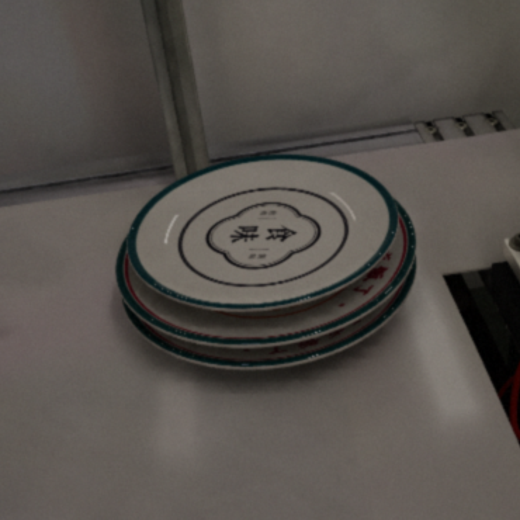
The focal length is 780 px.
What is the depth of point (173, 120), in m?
0.661
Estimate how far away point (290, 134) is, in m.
0.779
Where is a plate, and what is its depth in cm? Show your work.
Location: (277, 241)
Endpoints: (127, 255), (397, 210)
Size in the image = sqrt((397 - 127)^2 + (255 - 210)^2) = 274 px
Actual size: about 18.2 cm
Distance from the camera = focal length * actual size / size in the image = 780 * 18.2 / 274 = 51.8 cm
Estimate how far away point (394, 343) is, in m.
0.509
